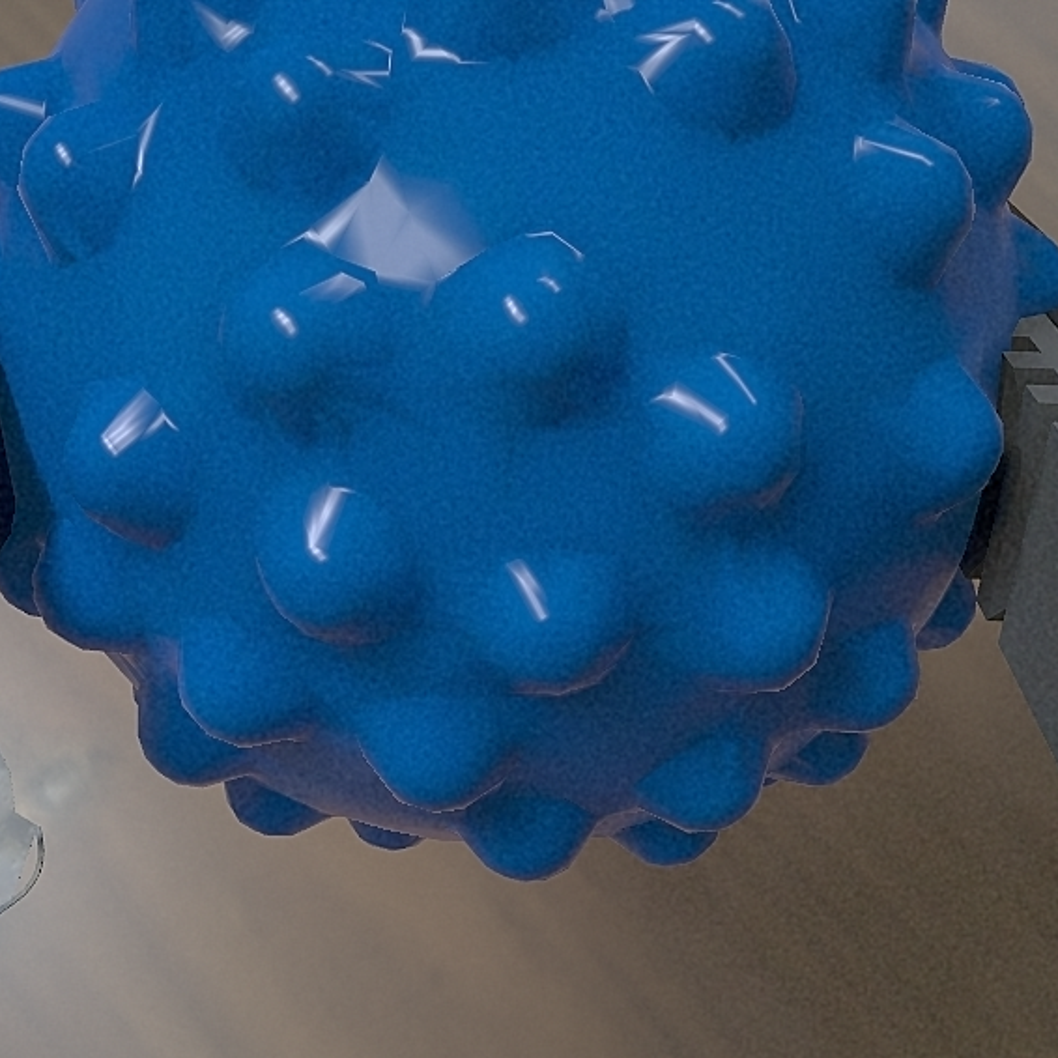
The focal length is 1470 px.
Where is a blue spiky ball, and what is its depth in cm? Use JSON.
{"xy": [500, 294], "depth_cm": 5.6}
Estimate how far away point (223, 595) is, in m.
0.065
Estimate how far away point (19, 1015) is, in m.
0.164
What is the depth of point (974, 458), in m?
0.065
